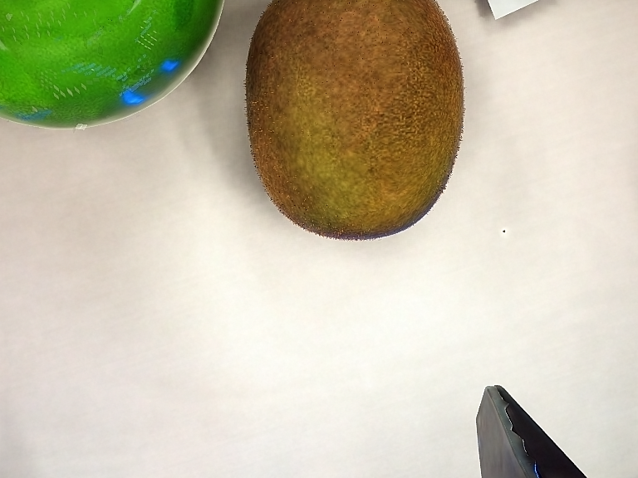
closer to viewer the surface at (350, 419) vs the brown kiwi at (348, 164): The brown kiwi at (348, 164)
the surface at (517, 1) distance from lens: 204mm
the surface at (507, 53) depth (from camera): 211mm
the surface at (605, 461) z distance from camera: 234mm
line length the brown kiwi at (348, 164) to the surface at (605, 461): 152mm
